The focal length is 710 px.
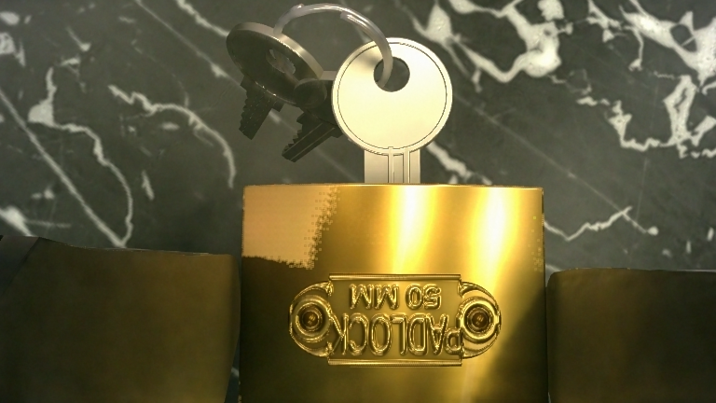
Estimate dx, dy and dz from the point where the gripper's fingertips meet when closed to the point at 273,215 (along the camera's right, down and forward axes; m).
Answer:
(-0.018, -0.005, 0.000)

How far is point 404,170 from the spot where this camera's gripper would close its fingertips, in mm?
14

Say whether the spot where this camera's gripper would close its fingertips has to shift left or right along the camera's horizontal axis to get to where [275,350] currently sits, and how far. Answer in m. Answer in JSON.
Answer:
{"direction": "left", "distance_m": 0.018}

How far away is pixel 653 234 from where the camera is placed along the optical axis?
0.660ft

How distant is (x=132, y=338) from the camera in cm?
6.1

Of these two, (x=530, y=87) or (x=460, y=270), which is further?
(x=530, y=87)

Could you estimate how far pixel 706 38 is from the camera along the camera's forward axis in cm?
21.0

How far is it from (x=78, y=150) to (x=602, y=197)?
142 mm

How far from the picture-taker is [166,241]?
18.1 cm

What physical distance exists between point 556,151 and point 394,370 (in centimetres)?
11.5

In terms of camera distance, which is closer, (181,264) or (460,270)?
(181,264)

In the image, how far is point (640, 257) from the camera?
20.0cm

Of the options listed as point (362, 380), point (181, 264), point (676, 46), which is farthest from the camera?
point (676, 46)

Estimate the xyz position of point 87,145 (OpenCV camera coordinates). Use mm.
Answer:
(-69, -14, 180)

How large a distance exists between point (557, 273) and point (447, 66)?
0.337 ft

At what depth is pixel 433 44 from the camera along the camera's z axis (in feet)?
0.645

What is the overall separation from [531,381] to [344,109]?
51mm

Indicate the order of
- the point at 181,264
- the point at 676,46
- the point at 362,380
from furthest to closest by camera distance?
the point at 676,46
the point at 362,380
the point at 181,264

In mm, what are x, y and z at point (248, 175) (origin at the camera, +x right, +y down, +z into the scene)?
(-29, -7, 186)

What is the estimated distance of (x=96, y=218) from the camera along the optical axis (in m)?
0.179

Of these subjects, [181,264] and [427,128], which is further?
[427,128]

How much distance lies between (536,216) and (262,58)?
5.3 centimetres

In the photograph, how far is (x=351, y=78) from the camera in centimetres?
11.6

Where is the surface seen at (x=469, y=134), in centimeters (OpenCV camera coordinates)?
(3.1, -1.8, 19.6)

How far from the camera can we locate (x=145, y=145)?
18.2 cm

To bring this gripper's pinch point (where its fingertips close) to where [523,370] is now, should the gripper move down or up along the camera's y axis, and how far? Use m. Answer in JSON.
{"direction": "down", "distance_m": 0.018}
